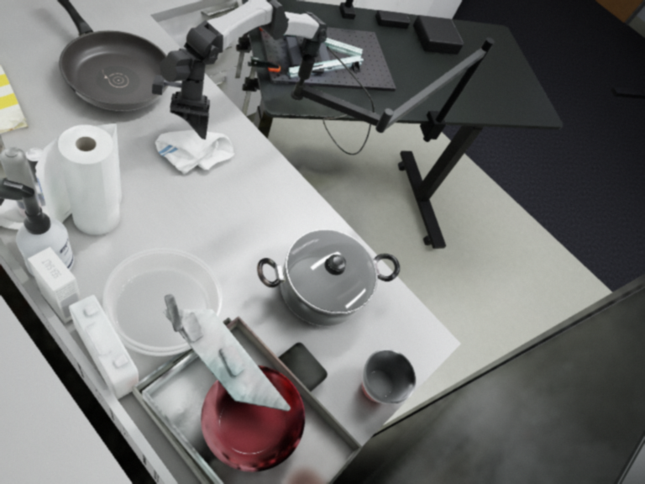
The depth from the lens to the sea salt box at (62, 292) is 1.06 metres.
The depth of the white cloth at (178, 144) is 1.45 metres.
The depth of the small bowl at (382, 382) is 1.28 metres.
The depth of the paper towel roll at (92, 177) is 1.11 metres.
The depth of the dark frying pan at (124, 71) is 1.60 metres.
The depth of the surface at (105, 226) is 1.28 metres.
